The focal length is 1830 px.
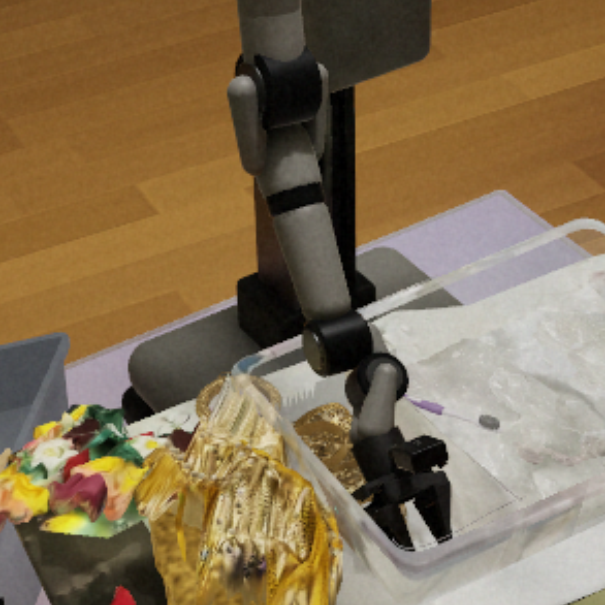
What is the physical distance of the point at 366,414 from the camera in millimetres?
1930

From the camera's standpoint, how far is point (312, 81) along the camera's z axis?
1926 millimetres

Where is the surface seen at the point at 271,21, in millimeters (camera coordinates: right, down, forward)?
(-32, -293, 1902)

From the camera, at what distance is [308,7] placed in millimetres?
2103

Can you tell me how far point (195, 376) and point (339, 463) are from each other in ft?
1.732

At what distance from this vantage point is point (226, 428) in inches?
79.08

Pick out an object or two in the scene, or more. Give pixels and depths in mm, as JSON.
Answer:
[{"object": "clear plastic box", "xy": [471, 290], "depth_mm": 2177}]

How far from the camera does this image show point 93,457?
2.062 m

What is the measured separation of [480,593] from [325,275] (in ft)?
1.203

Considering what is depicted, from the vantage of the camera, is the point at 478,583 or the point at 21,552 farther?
the point at 21,552

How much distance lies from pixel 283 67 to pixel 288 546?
0.495 metres

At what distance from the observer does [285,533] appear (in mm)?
1845

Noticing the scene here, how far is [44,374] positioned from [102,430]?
44.0 cm

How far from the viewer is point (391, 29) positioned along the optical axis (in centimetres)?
216.1

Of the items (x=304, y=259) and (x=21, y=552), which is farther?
(x=21, y=552)

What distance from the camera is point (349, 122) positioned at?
236.3 cm

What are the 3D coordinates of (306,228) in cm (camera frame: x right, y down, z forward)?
(0.4, -7.9, 195.2)
